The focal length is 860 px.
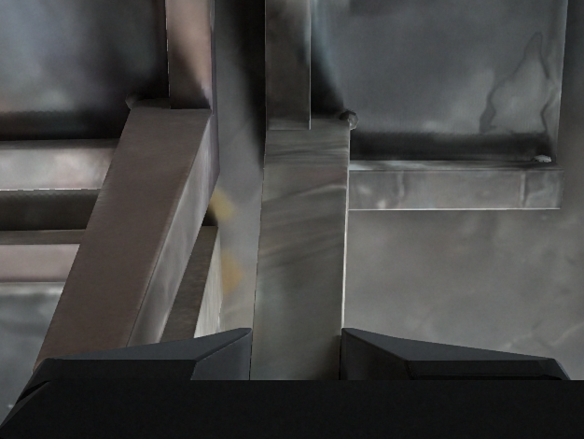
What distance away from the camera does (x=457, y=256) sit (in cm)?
35.8

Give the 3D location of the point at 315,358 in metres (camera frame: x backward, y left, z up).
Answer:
(-0.166, -0.005, -0.027)

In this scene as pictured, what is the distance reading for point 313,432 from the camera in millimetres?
89

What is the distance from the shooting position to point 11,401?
37.3cm

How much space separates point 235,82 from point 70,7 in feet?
0.222

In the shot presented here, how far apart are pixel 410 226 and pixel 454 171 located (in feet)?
0.133

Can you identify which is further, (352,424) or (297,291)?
(297,291)

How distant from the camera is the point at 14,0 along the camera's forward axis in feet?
1.055

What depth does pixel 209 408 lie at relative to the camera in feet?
0.301

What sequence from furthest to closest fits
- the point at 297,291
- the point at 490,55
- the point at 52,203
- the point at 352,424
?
the point at 52,203, the point at 490,55, the point at 297,291, the point at 352,424

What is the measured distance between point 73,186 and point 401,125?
12.8 cm

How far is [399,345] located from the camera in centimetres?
12.4

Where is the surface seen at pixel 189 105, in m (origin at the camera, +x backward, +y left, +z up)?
(-0.318, 0.038, 0.042)

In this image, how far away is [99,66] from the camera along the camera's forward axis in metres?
0.329

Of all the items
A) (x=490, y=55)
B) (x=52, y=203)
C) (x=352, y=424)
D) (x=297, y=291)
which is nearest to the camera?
(x=352, y=424)

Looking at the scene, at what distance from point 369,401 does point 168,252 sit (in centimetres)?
13.0

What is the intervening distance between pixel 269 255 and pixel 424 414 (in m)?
0.122

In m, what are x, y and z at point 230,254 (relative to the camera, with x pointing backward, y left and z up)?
(-0.358, 0.025, -0.014)

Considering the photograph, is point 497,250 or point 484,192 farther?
point 497,250

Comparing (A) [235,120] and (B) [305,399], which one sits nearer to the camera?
(B) [305,399]

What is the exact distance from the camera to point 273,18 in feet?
1.000

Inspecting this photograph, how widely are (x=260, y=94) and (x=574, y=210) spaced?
136 millimetres

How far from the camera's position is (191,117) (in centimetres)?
30.9
